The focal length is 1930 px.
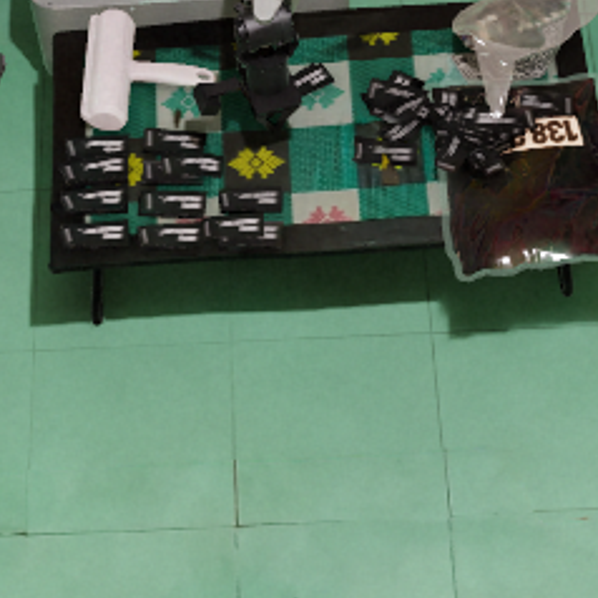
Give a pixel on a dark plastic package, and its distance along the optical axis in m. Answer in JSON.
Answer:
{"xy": [551, 179], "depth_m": 2.694}

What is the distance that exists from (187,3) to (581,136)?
2.129 ft

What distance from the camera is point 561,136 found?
2733 mm

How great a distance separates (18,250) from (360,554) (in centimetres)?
74.1

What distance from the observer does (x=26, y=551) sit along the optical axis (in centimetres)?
274.0

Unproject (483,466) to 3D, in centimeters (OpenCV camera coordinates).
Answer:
(26.4, 23.9, 278.7)

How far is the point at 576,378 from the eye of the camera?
2856mm

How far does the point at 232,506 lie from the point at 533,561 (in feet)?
1.411

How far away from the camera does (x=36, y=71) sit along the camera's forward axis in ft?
10.490

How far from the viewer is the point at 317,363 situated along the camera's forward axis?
9.466ft

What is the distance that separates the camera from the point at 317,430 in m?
2.826

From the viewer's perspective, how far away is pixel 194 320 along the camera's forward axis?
293.2cm

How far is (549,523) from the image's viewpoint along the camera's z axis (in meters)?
2.736

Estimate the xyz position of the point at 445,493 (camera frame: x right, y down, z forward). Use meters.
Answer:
(0.208, 0.277, 2.766)
